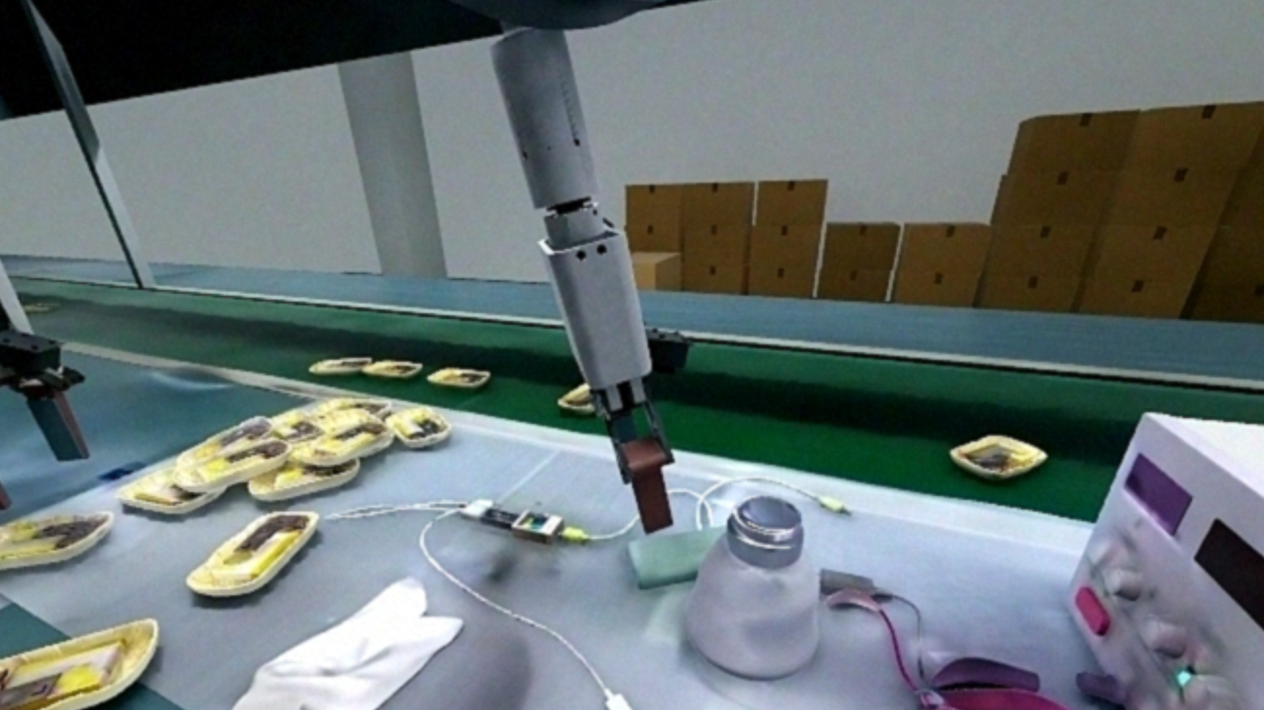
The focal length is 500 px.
the white rounded bottle span: 0.112 m.
the white rounded bottle - width: 0.080 m.
the cream rounded tray at (24, 537) range from camera: 0.435 m.
direct distance the cream rounded tray at (24, 537)–the white cloth at (308, 703): 0.369 m.
the white cloth at (308, 703) distance from lens: 0.296 m.
